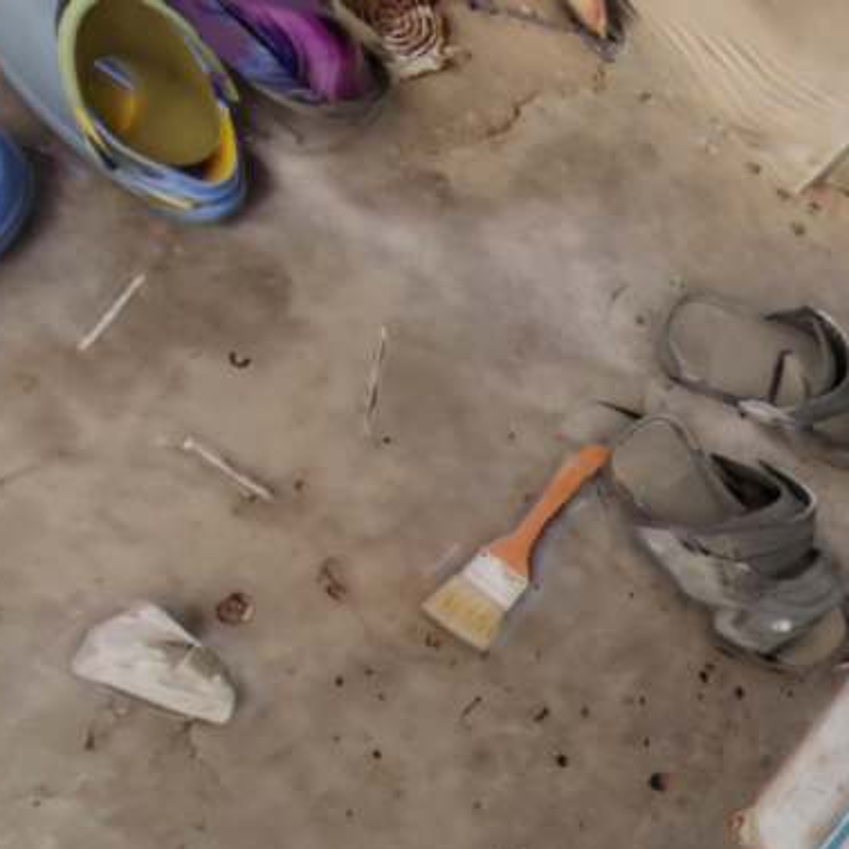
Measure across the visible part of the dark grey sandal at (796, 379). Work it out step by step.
Actual size ~ 9.0 cm
Opposite edges: (775, 424), (827, 316)
Size in the image = sqrt((827 - 775)**2 + (424 - 316)**2) = 120 px
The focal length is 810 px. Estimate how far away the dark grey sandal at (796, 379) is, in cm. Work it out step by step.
Depth = focal length * actual size / size in the image = 810 * 9.0 / 120 = 60.8 cm
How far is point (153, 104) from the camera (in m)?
0.599
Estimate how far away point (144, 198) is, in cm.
59.0
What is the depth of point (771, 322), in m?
0.664
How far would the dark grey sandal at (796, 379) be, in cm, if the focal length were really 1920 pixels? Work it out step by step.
Depth = focal length * actual size / size in the image = 1920 * 9.0 / 120 = 144.0 cm
